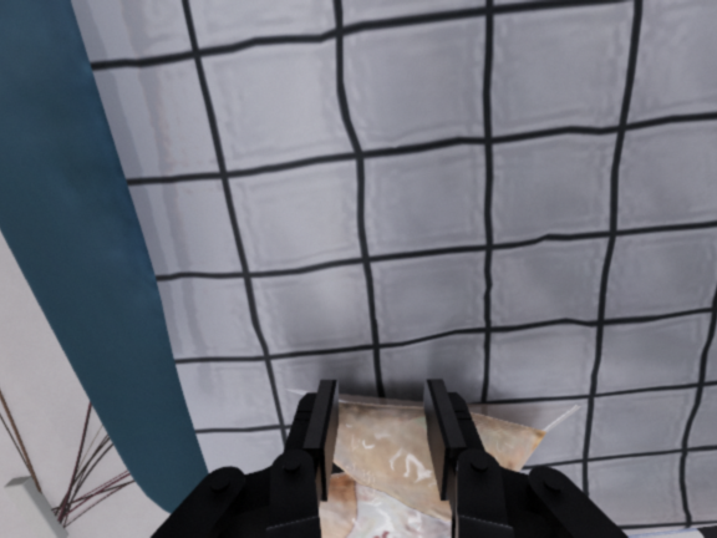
Looking at the point at [66, 54] and the point at [169, 518], what sits nearer the lens is the point at [169, 518].
The range from the camera to the point at [632, 141] is 0.120 meters.
Of the two, the point at [388, 158] and the point at [532, 523], the farther is the point at [388, 158].
The point at [386, 5] is at a depth of 0.107 meters.
Relative to the camera, the point at [402, 143] sits at a depth of 0.121 meters.
